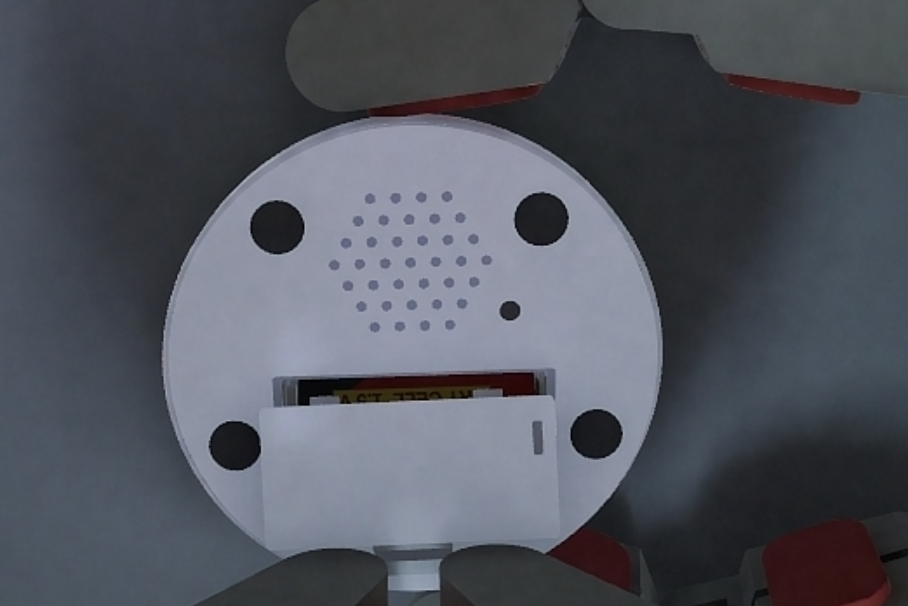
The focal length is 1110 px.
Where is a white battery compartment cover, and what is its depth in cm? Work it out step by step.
Pixel: (489, 453)
Opposite edges: (262, 490), (558, 477)
Span in the image = √((558 - 262)² + (490 - 477)²) = 296 px
Physical span ≈ 5.0 cm
Distance = focal length × physical span / span in the image = 1110 × 5.0 / 296 = 18.8 cm
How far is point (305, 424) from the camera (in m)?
0.19
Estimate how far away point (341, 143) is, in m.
0.19
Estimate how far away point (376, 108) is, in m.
0.19
